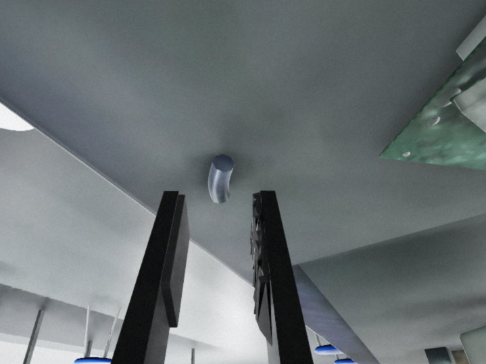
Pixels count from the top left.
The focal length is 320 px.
The side of the gripper that the spot at pixel <169, 141> is on is the left.
To line the gripper up with the spot at pixel <405, 299>, it needs to move 20 centimeters right.
In the photo, the spot at pixel <374, 154> is found to the right of the gripper.
